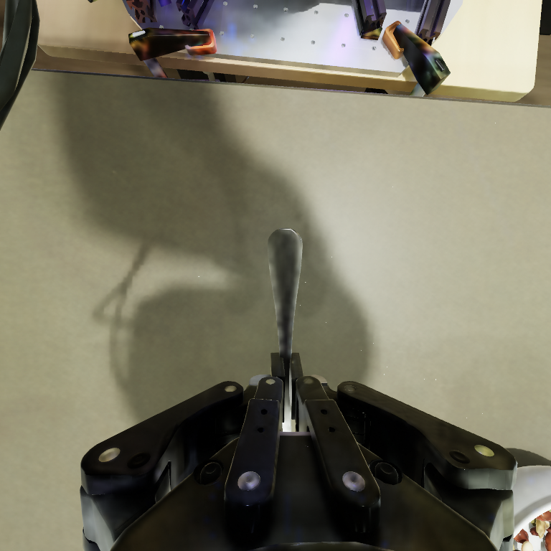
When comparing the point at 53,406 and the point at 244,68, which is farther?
the point at 244,68

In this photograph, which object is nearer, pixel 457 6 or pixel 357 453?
pixel 357 453

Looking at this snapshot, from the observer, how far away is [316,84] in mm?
1201

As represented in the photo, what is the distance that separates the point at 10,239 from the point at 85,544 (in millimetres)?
314

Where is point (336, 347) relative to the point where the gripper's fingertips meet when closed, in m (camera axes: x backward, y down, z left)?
(-0.088, 0.013, -0.055)

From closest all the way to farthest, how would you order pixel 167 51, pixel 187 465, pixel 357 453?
pixel 357 453, pixel 187 465, pixel 167 51

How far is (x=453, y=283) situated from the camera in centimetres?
25.1

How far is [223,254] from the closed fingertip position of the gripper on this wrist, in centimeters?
13.8

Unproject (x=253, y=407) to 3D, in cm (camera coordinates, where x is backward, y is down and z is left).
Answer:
(-8.9, 4.7, 0.8)

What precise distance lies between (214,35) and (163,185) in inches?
8.91

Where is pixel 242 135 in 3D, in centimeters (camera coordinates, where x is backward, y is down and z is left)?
(-25.9, -14.7, 3.4)

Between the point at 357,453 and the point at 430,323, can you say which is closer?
the point at 357,453

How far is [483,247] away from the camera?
0.252 m

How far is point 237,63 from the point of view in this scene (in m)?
0.331

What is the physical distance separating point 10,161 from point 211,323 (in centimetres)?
27.4

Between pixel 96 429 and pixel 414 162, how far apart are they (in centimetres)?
42.5

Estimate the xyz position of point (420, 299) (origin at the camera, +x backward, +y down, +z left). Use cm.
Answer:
(-25.1, 2.4, -14.7)

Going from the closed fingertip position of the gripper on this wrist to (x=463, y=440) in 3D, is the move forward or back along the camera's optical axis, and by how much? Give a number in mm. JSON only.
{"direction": "back", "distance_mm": 84}

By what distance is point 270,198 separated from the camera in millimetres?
256

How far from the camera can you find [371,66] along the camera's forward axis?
0.322 metres

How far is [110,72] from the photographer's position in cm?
121.9

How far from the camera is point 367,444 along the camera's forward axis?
0.343 feet

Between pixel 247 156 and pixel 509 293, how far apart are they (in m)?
0.302

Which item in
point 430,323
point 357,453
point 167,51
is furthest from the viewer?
point 167,51

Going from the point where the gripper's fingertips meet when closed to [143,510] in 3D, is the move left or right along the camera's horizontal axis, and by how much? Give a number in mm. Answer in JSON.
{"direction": "left", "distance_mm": 40}

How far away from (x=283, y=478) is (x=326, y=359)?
0.191m

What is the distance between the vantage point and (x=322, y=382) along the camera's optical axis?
0.407ft
